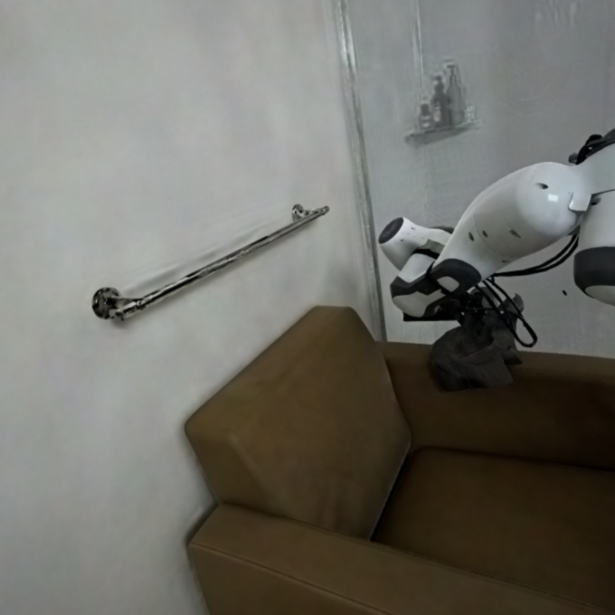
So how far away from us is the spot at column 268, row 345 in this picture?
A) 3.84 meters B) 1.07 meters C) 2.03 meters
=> B
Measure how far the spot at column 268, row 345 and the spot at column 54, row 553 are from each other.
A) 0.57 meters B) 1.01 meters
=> A
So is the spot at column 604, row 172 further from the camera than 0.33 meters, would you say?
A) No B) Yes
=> B
